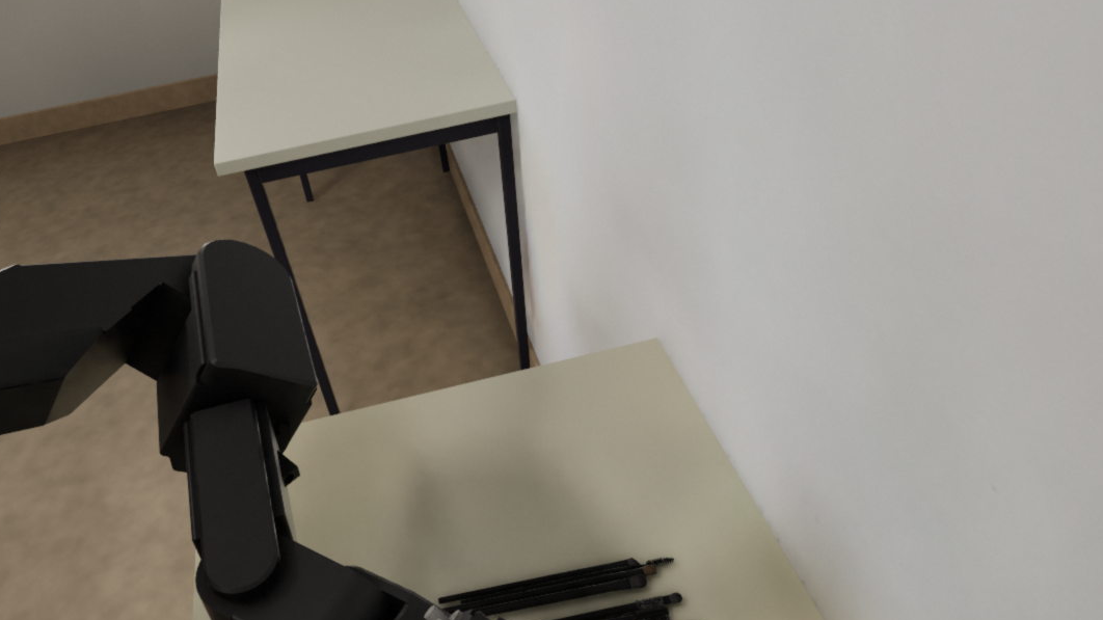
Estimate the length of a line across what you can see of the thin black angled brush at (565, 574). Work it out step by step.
Physical size ≈ 17.4 cm
Endpoints: (438, 600), (637, 560)
Size in the image = √((637 - 438)² + (600 - 560)²) = 203 px
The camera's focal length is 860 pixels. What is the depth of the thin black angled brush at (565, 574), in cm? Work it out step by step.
Distance = focal length · physical size / size in the image = 860 · 17.4 / 203 = 73.7 cm
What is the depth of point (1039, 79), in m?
0.353
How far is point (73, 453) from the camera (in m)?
1.981
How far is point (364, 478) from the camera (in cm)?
85.8
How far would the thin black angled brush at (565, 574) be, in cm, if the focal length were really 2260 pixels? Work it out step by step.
Distance = focal length · physical size / size in the image = 2260 · 17.4 / 203 = 193.7 cm
